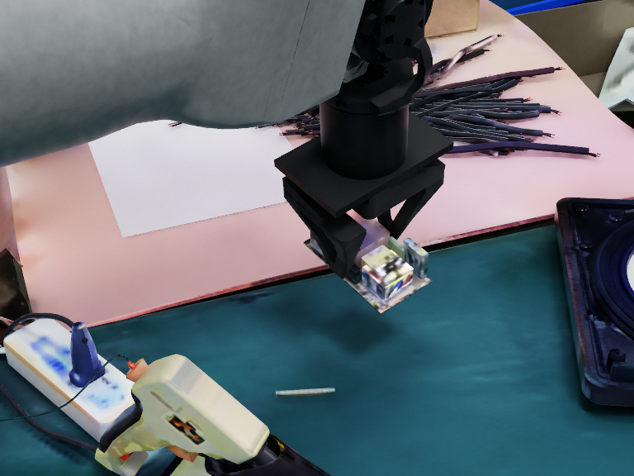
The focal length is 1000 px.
The nearer to the camera, of the surface at <632, 16> and the surface at <0, 411>, is the surface at <0, 411>.
In camera coordinates, the blue plug near <90, 364> has a depth of 0.702 m.
The additional distance from the camera to the surface at <586, 49>, beyond the black wire near <464, 91>, is 0.596 m.
The depth of the yellow soldering gun near <167, 390> is 0.561 m.
Of the surface at <486, 132> and the surface at <40, 298>, the lower depth value goes to the surface at <40, 298>.
Between the surface at <155, 150> and the surface at <459, 314>, the nearer to the camera turns out to be the surface at <459, 314>.
